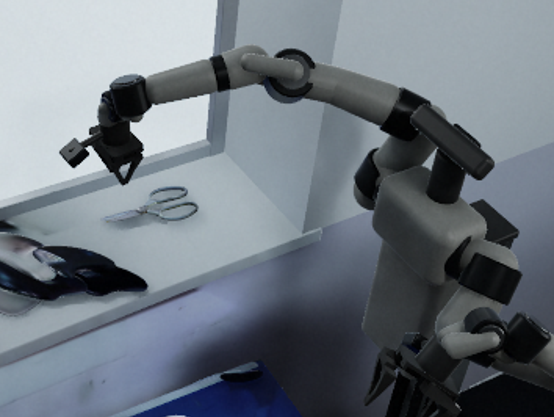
Query: Can you measure point <288, 173> to the grey scissors at <113, 218> (m)?
Result: About 0.38 m.
Query: Depth check: which is nearer the camera, point <506, 19> or point <127, 99>?
Result: Point <127, 99>.
Query: Give me the depth of the grey scissors at <113, 218>. [m]
Result: About 2.15 m.
Query: Given 5 m, is point <288, 173> nearer the camera than that?
Result: Yes.
Query: Guess how far point <346, 157> is from the lens. [m]
Result: About 2.13 m.
Query: At what distance from the camera does point <399, 119> appear (m)?
Result: About 1.81 m.
Query: Quick one: depth of point <370, 193> (m)?
Result: About 1.92 m.
